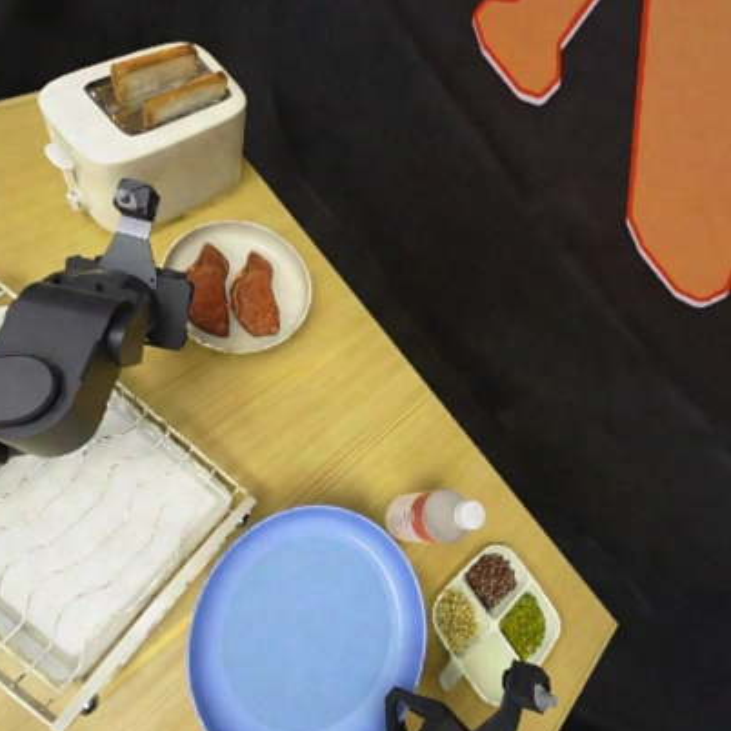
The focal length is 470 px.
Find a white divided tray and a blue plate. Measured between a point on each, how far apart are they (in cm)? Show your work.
White divided tray: at (475, 666), depth ≈ 64.5 cm
Blue plate: at (313, 699), depth ≈ 42.0 cm
Difference in the image plane ≈ 22.7 cm
Depth difference = 64.5 − 42.0 = 22.5 cm
Distance = √(difference in the image plane² + depth difference²) = √(22.7² + 22.5²) = 32.0 cm
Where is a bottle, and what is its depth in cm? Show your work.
Position in the image: (420, 526)
Edge pixels: (427, 491), (427, 541)
Size in the image = 541 − 491 = 50 px
Real size ≈ 5.8 cm
Depth = focal length × real size / size in the image = 470 × 5.8 / 50 = 54.5 cm
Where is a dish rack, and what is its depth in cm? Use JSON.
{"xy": [195, 566], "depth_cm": 45.6}
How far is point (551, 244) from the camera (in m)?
0.55
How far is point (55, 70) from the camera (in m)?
1.04
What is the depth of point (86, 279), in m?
0.35
